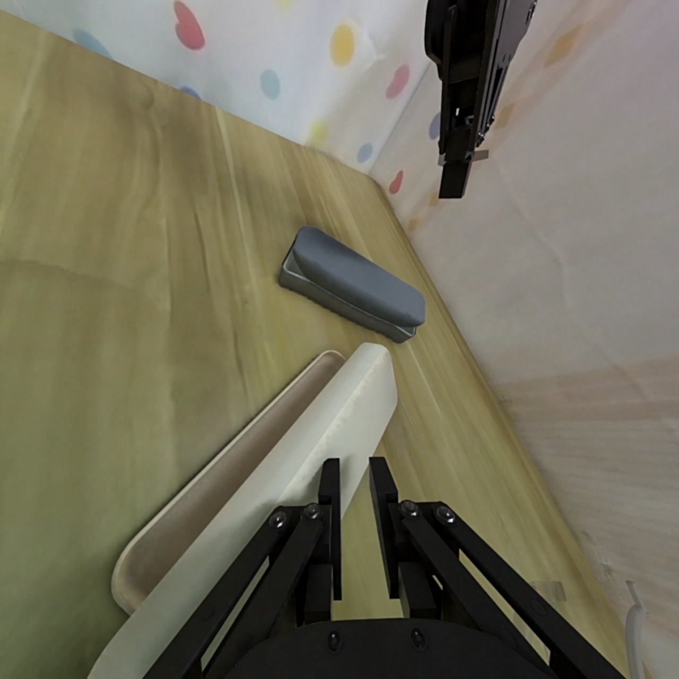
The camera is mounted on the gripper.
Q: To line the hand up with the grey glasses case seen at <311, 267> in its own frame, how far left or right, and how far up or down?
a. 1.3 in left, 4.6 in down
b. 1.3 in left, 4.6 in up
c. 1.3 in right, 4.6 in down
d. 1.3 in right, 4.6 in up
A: b
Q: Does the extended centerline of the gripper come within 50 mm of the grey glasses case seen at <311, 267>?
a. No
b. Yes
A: a
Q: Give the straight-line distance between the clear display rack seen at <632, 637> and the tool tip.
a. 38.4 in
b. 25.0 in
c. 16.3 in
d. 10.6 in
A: d
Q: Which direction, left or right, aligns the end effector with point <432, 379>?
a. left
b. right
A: b
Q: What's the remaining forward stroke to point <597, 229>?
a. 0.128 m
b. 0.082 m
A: a
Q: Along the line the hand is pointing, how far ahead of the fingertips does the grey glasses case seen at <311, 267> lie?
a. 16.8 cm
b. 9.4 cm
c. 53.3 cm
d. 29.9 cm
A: b
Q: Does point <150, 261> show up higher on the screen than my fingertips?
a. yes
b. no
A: a
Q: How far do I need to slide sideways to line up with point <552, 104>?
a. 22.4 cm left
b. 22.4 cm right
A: b
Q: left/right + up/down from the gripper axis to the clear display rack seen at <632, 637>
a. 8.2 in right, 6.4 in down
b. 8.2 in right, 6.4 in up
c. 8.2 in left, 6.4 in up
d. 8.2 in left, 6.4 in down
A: a
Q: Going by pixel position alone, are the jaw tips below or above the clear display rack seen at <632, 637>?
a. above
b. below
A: a
